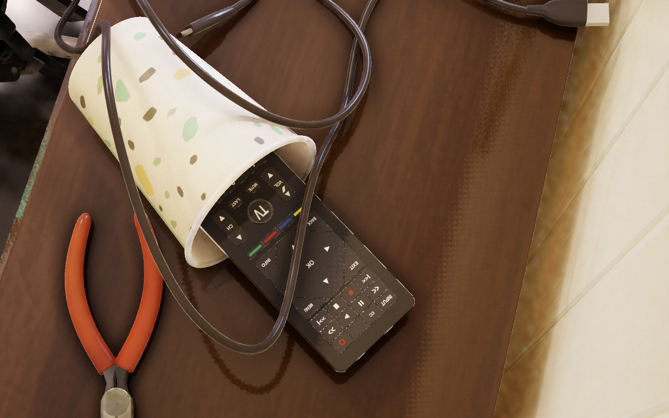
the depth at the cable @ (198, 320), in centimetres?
49.8 cm

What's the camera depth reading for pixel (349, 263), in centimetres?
57.7 cm

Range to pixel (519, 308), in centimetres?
81.4 cm

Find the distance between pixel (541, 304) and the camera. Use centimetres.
70.4 cm

